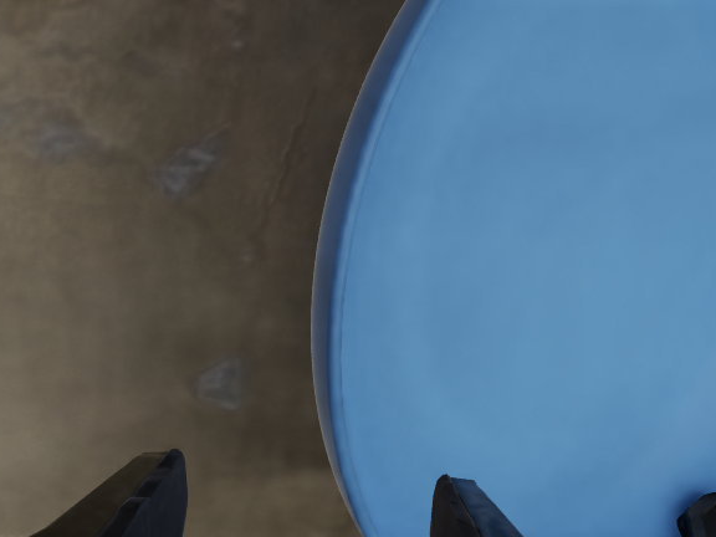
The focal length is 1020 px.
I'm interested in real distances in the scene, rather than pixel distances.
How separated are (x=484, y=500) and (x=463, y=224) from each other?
9.9 centimetres

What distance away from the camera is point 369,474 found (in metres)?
0.22

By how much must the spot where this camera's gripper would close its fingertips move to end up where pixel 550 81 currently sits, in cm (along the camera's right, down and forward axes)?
(5.0, -6.8, 8.6)

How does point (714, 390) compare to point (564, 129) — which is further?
point (714, 390)

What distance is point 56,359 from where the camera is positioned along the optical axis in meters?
0.30

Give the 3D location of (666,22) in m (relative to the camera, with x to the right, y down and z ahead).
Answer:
(0.075, -0.059, 0.248)

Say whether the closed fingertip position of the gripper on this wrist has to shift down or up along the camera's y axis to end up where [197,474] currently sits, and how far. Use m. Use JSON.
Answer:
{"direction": "down", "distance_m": 0.040}

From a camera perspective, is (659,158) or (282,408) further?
(282,408)

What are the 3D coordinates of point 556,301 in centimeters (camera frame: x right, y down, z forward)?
(4.9, 0.8, 25.5)

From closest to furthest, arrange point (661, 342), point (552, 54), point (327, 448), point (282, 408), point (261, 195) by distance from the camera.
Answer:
point (327, 448) → point (552, 54) → point (661, 342) → point (261, 195) → point (282, 408)

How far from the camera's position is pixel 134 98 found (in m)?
0.29

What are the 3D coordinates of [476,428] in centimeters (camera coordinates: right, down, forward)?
(2.9, 3.8, 24.6)

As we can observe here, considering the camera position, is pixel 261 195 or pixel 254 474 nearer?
pixel 261 195

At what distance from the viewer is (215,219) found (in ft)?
1.01

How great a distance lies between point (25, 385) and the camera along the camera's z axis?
300 millimetres

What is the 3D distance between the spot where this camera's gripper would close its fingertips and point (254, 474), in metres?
0.20

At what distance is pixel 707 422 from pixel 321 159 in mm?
139

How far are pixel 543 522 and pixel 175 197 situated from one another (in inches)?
5.47

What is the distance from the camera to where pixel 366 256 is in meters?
0.21

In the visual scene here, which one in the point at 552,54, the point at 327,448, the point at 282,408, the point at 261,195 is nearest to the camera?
the point at 327,448

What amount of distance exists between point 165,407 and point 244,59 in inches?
4.31

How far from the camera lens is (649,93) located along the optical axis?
0.25 metres

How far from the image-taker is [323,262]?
0.585 feet

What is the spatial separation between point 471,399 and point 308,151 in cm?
10.5

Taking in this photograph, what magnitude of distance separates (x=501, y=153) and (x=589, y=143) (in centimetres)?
3.1

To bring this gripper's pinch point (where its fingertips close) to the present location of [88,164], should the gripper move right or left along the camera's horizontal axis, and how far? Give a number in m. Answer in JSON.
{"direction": "left", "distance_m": 0.069}

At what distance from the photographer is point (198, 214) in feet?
1.00
